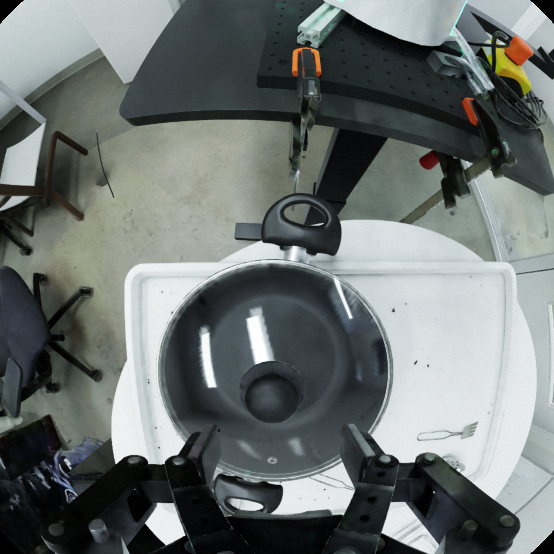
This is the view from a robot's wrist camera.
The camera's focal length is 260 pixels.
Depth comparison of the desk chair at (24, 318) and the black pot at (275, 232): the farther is the desk chair.
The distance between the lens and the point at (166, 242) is 108 centimetres.
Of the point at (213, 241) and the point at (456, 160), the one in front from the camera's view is the point at (456, 160).
